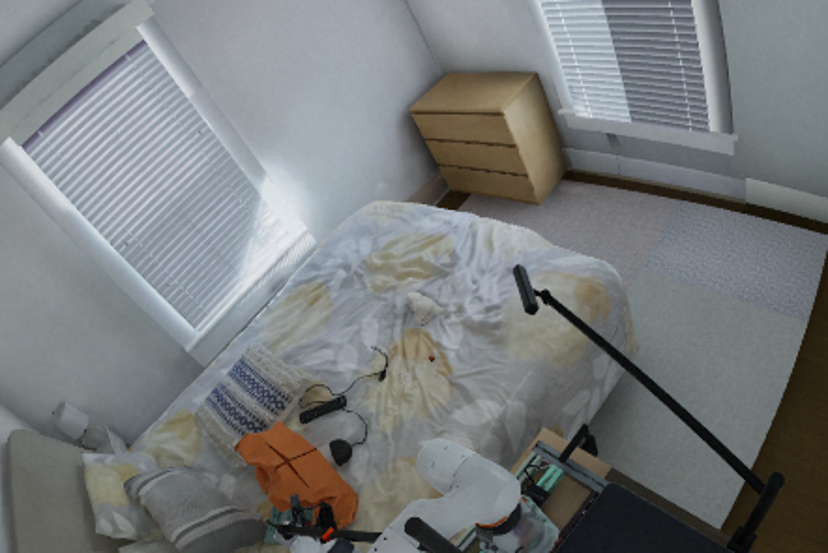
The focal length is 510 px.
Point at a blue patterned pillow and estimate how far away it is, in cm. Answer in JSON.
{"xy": [253, 379], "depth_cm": 214.8}
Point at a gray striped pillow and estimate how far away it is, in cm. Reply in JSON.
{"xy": [175, 492], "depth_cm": 179.5}
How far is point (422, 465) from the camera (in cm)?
106.6
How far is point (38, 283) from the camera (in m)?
2.313
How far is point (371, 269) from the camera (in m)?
2.417
